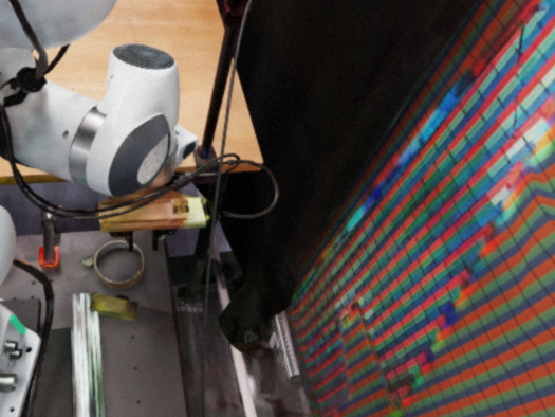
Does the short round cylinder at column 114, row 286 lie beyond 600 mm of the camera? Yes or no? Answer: Yes
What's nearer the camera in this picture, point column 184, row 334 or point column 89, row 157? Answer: Point column 89, row 157
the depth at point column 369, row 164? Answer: Approx. 1099 mm
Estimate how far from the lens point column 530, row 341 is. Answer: Approx. 728 mm
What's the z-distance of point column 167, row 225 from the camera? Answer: Approx. 611 mm
